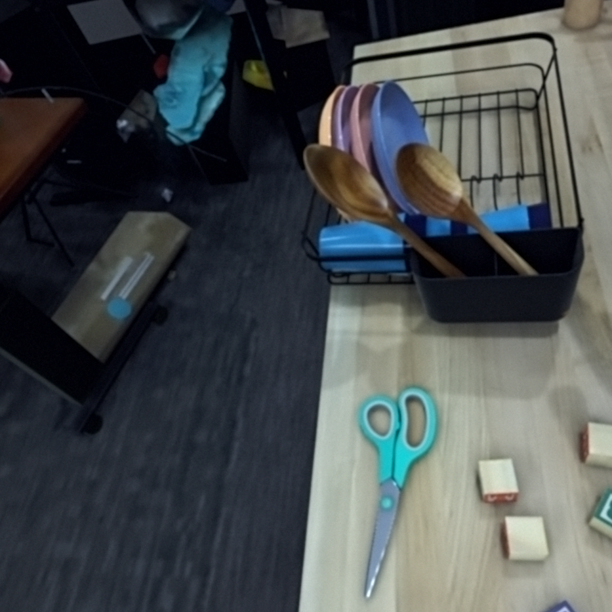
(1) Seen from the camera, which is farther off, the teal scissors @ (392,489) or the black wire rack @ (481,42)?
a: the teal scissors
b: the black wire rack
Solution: b: the black wire rack
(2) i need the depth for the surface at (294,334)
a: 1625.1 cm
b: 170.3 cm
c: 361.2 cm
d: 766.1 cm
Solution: b: 170.3 cm
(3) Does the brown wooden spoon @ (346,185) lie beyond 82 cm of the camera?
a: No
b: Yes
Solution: a: No
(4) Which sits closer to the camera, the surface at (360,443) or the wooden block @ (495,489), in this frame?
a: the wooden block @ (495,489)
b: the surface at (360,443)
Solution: a: the wooden block @ (495,489)
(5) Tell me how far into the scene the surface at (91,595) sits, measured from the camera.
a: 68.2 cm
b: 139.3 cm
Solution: b: 139.3 cm
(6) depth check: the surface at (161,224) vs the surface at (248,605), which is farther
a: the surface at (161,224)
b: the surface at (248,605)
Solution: a: the surface at (161,224)
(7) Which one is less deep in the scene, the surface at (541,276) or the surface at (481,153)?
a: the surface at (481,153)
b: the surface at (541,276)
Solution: b: the surface at (541,276)
